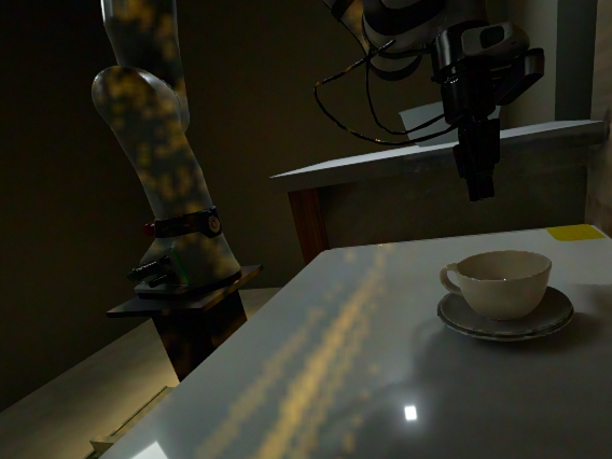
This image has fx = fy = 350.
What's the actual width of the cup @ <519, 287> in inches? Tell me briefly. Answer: Looks like 4.9 inches.
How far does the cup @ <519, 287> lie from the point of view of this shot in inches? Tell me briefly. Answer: Estimated at 14.7 inches.
